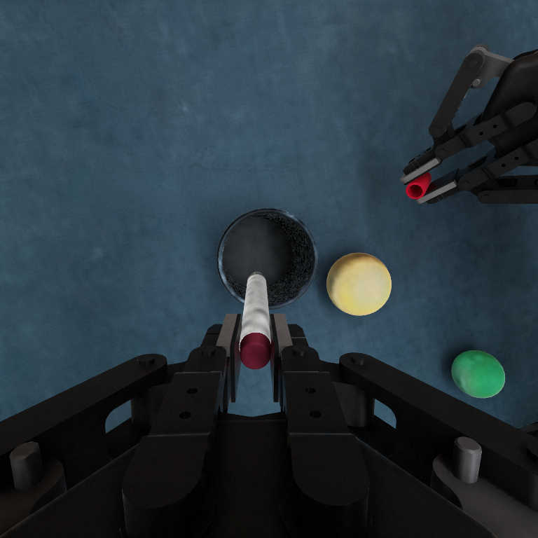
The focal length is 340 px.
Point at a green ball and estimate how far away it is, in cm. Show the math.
Pixel: (470, 370)
Edges: (478, 350), (478, 397)
Apparent size = 397 - 350 = 47 px
True size: about 5.2 cm
Depth = focal length * true size / apparent size = 340 * 5.2 / 47 = 37.6 cm
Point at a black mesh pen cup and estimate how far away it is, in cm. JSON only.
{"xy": [242, 242], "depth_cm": 36.5}
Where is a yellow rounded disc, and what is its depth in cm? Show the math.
Pixel: (363, 291)
Edges: (326, 284), (391, 284)
Apparent size = 391 - 326 = 65 px
True size: about 6.4 cm
Depth = focal length * true size / apparent size = 340 * 6.4 / 65 = 33.5 cm
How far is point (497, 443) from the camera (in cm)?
7.1
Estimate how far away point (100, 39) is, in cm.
32.9
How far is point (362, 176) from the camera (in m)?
0.377
